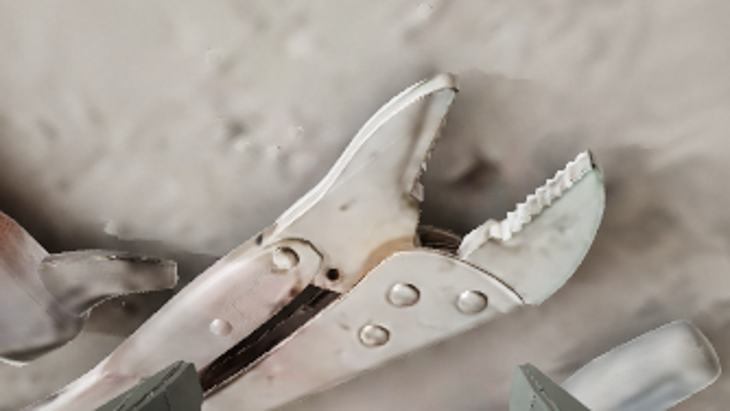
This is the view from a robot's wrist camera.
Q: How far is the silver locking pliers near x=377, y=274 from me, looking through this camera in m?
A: about 0.212 m
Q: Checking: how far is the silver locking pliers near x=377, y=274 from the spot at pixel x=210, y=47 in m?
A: about 0.070 m
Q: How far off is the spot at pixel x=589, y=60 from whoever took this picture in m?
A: about 0.191 m
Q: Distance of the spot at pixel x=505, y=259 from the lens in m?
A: about 0.209 m
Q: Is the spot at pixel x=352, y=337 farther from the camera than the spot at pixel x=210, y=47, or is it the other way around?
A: the spot at pixel x=352, y=337
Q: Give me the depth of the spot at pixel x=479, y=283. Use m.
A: about 0.212 m
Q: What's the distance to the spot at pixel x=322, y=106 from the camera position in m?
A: about 0.203 m
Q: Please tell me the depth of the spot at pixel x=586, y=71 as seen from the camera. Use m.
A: about 0.193 m
